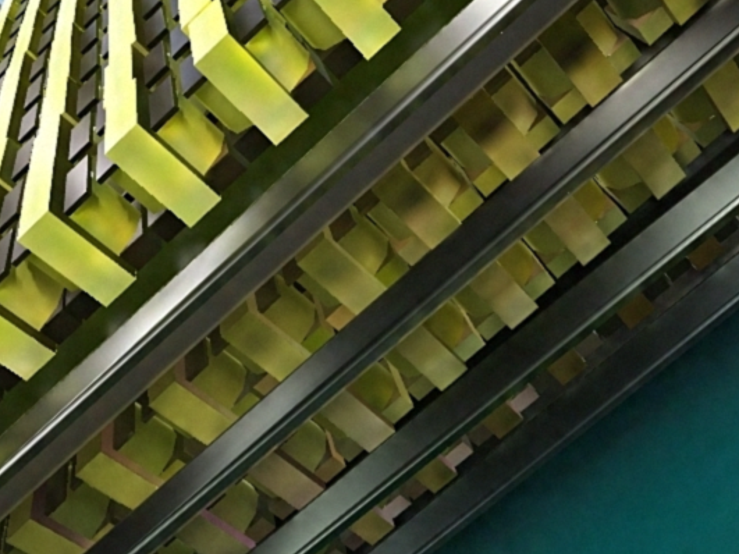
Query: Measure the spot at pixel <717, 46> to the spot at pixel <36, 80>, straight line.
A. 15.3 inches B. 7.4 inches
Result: B.
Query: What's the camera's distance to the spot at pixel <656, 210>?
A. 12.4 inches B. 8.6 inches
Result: B.
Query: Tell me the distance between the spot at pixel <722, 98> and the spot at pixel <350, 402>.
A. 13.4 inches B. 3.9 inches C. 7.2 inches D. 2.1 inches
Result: B.
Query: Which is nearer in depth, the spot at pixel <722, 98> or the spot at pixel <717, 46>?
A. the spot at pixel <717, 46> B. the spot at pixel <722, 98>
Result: A.
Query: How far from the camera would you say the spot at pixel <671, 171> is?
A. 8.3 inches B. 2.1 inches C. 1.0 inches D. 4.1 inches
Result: A.
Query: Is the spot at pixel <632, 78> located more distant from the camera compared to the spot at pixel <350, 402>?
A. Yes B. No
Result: B.
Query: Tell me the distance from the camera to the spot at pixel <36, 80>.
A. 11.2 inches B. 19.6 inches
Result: A.
